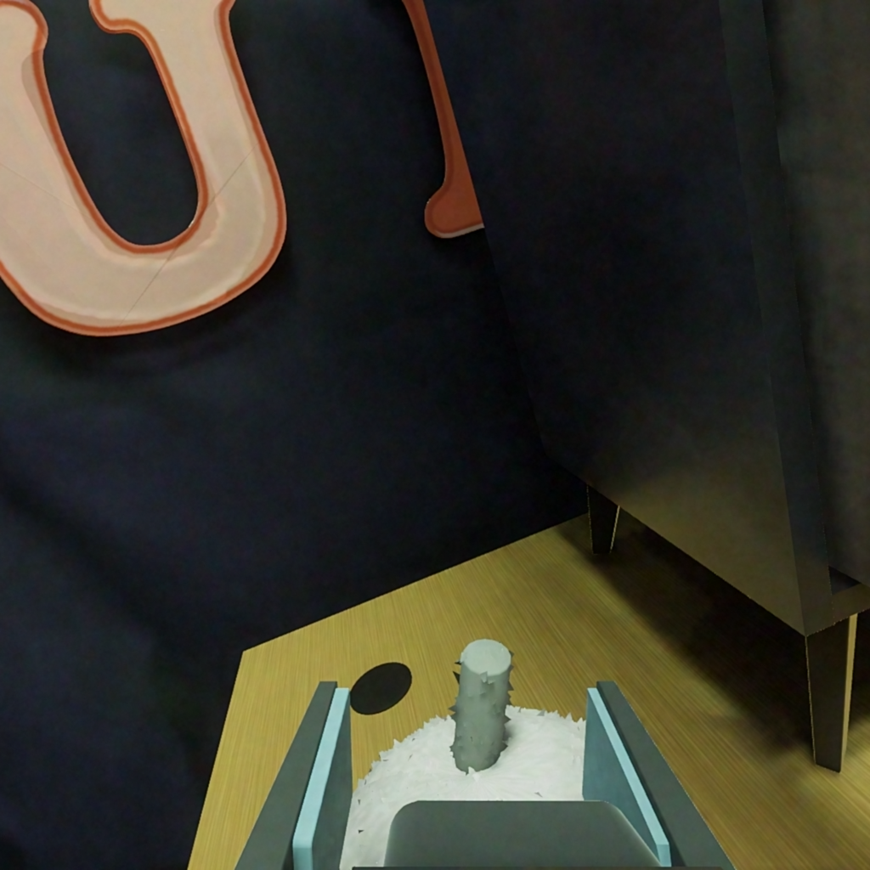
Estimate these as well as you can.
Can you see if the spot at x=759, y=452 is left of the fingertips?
no

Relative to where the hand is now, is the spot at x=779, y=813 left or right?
right

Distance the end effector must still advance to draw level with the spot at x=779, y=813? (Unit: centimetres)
13.0

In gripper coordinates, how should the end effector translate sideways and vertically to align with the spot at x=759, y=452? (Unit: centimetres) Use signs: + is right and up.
(13.2, 4.6)

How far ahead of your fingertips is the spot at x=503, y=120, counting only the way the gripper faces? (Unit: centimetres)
28.3

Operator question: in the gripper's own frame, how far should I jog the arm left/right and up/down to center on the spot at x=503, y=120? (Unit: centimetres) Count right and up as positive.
(3.9, 24.2)

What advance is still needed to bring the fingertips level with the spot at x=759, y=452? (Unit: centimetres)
11.1

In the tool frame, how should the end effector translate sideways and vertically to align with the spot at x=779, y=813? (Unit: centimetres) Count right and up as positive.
(17.5, -15.3)

